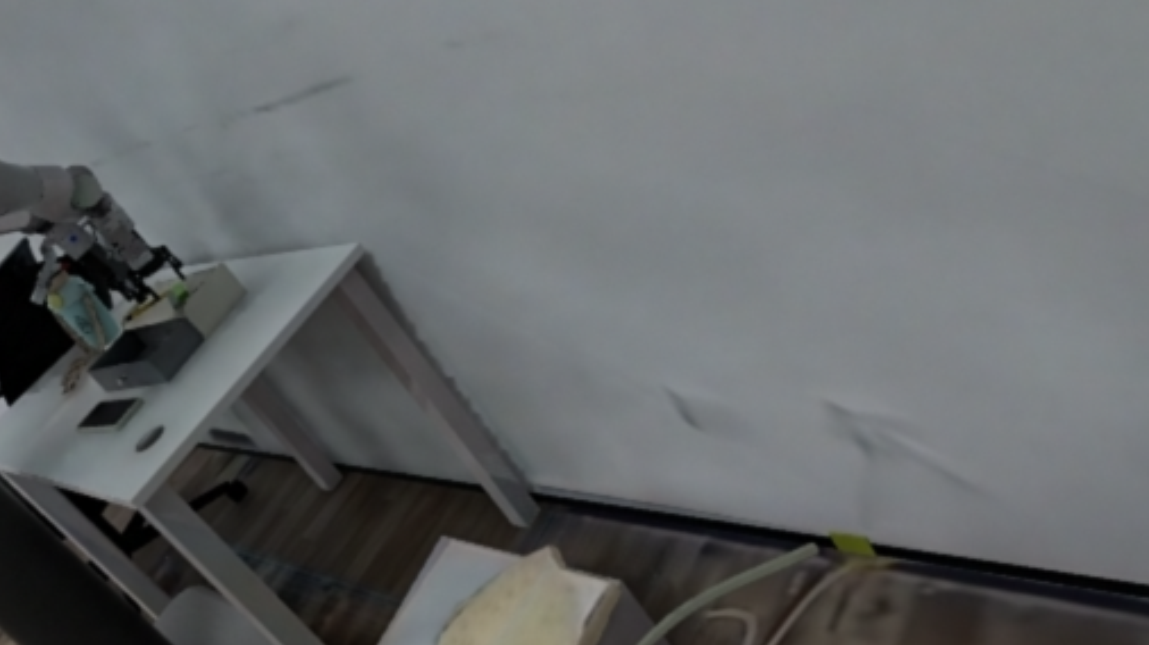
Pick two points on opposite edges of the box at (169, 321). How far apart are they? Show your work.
Actual size ≈ 33.7 cm
Endpoints: (106, 390), (224, 264)
Size in the image = √((224 - 106)² + (390 - 264)²) = 173 px
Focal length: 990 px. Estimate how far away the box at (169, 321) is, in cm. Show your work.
Distance = focal length · actual size / size in the image = 990 · 33.7 / 173 = 192.8 cm
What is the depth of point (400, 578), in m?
2.22
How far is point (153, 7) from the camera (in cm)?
169.5
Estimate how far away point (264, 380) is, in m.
2.59
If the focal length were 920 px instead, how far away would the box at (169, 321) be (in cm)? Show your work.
Distance = focal length · actual size / size in the image = 920 · 33.7 / 173 = 179.2 cm
